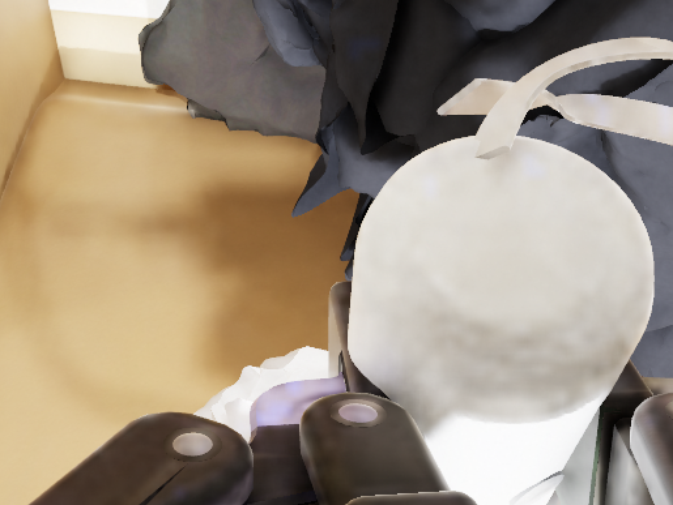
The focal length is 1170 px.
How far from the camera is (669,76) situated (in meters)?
0.361

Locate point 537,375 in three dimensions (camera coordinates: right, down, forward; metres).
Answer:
(0.020, 0.012, 0.120)

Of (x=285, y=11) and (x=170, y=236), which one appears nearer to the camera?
(x=285, y=11)

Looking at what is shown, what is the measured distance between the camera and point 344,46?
1.478ft

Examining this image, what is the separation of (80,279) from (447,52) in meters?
0.300

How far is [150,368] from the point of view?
0.606 meters

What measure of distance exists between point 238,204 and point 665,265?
30.3 cm

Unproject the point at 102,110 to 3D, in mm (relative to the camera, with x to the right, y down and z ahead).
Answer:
(-147, -89, 730)

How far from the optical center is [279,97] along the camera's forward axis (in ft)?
2.224

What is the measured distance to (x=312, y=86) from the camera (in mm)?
667

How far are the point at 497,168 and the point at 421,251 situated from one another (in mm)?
14

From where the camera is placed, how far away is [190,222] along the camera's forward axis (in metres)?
0.659

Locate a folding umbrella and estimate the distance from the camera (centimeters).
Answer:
(531, 329), 12.0 centimeters

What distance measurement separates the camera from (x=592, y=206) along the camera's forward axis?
0.127 m

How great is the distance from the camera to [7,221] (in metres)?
0.681

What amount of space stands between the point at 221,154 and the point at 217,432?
576 mm
